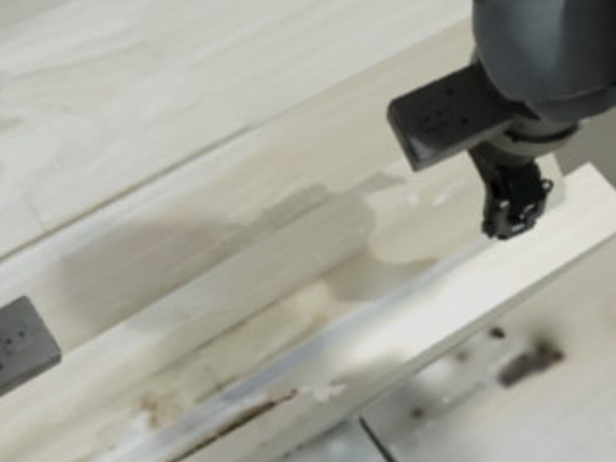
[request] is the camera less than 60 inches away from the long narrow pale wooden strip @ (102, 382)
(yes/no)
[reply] Yes.
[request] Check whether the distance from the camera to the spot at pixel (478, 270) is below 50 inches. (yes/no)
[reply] Yes.
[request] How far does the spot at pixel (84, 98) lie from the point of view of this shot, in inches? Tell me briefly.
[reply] Maybe 47.8 inches.
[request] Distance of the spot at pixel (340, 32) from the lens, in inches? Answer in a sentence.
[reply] It's roughly 48.1 inches from the lens.
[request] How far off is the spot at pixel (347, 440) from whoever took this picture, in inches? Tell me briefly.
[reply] Estimated at 39.8 inches.
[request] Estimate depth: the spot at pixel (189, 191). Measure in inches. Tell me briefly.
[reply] Somewhere near 44.9 inches.
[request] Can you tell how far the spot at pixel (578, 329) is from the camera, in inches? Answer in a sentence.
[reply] I'd say 41.0 inches.
